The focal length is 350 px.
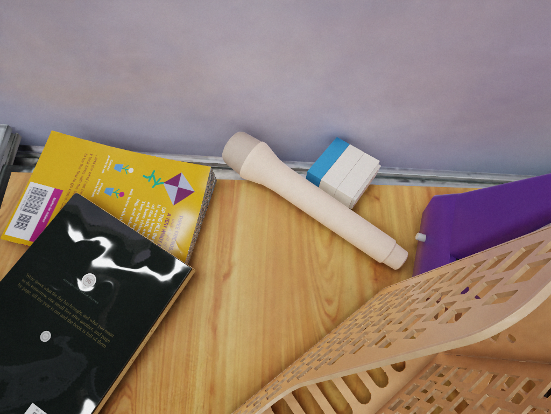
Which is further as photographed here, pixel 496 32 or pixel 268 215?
pixel 268 215

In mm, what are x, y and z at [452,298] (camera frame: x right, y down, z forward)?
(87, 45, 172)

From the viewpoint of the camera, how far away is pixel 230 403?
0.339 metres

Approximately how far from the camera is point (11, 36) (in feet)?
0.984

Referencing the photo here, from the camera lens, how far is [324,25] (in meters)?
0.277

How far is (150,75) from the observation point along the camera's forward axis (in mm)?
338

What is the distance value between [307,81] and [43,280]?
1.051ft

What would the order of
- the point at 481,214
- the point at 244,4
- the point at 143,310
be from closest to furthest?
the point at 244,4 < the point at 481,214 < the point at 143,310

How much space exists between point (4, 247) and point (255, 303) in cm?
27.8

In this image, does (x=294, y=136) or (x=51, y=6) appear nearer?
(x=51, y=6)

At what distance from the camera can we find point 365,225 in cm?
37.7

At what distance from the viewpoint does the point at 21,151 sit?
46.6cm

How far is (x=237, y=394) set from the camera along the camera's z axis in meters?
0.342

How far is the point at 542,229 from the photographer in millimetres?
171

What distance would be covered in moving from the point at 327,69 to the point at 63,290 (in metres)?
0.328

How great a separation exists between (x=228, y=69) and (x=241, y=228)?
17.0 cm

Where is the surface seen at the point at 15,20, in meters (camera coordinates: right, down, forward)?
(-0.210, -0.151, 0.283)
